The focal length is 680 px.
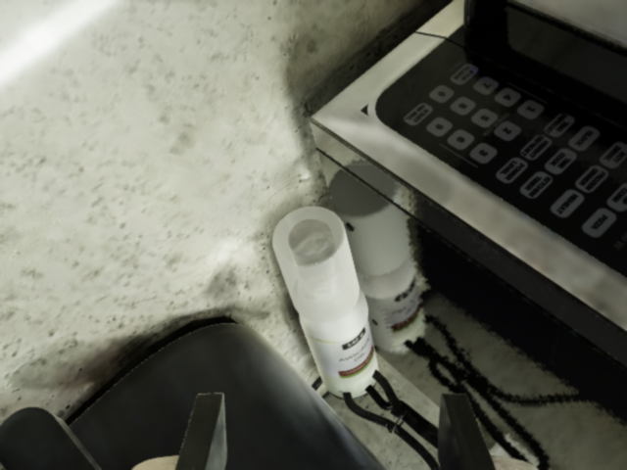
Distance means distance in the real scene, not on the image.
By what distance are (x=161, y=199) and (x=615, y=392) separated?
0.844 ft

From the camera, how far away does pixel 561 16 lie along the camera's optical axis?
334mm

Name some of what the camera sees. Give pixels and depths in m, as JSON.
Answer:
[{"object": "cooking oil bottle", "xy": [311, 242], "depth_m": 0.451}]

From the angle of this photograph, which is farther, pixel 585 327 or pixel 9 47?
pixel 585 327

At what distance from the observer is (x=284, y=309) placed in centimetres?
54.3

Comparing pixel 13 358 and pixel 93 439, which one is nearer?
pixel 13 358

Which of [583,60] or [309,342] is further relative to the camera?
[309,342]

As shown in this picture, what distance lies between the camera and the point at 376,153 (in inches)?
14.39

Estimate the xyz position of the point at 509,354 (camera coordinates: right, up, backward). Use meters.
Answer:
(0.115, -0.070, -0.395)

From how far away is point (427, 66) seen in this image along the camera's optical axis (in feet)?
1.270

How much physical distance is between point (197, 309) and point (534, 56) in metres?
0.267

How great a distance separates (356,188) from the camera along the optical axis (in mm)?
407

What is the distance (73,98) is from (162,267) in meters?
0.135

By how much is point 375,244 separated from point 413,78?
0.375ft

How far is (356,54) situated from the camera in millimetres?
429

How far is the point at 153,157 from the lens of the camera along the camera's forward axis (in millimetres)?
363

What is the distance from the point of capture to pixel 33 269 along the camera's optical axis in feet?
1.147

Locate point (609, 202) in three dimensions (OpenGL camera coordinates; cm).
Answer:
(13.8, 1.5, -31.4)
